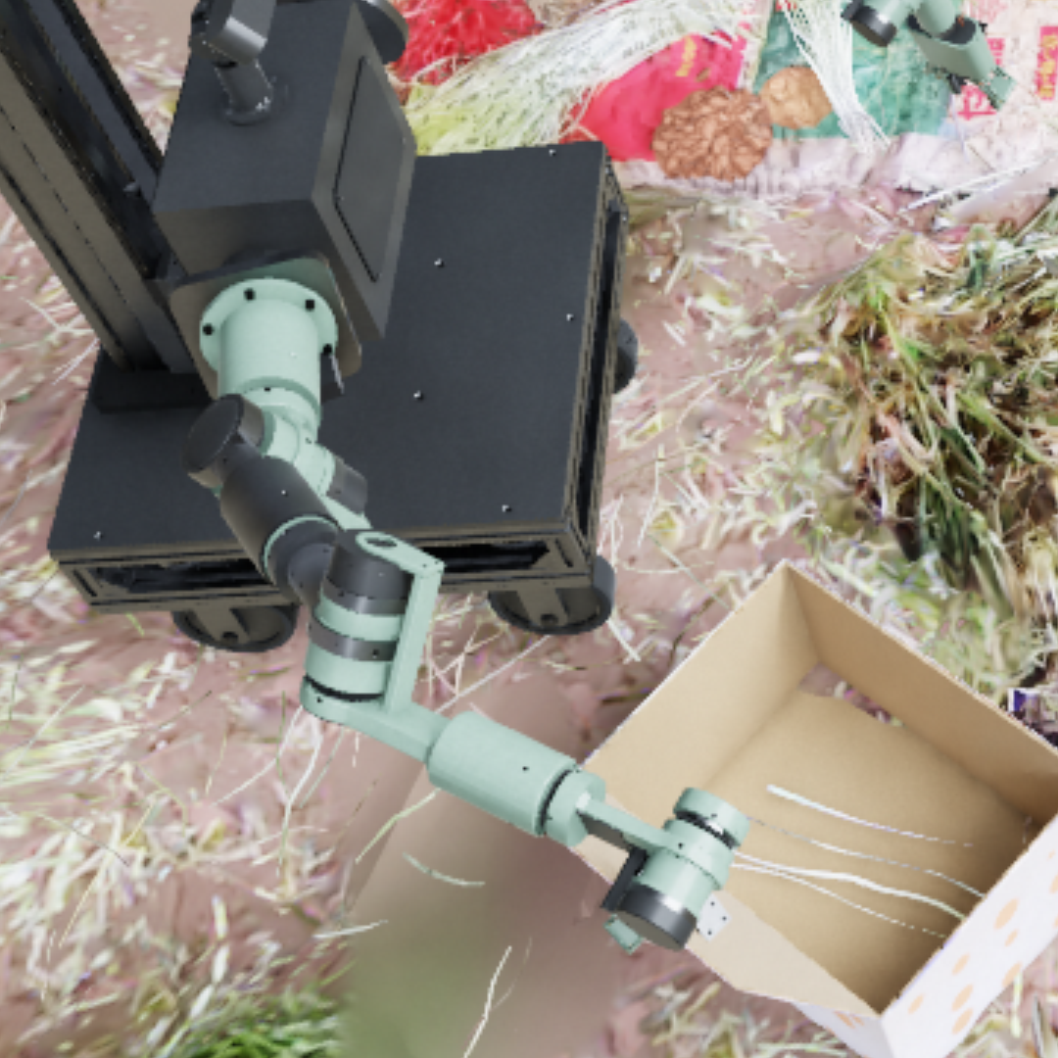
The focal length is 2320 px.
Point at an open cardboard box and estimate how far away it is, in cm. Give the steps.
Position in the image: (927, 983)
Opposite edges: (670, 673), (1019, 972)
Span in the image = √((1019 - 670)² + (972 - 673)²) = 460 px
Physical span ≈ 47.5 cm
Distance from the camera = focal length · physical span / span in the image = 2320 · 47.5 / 460 = 239.6 cm
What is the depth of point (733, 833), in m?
1.65
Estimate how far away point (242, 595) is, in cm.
256.6
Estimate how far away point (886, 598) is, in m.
2.68
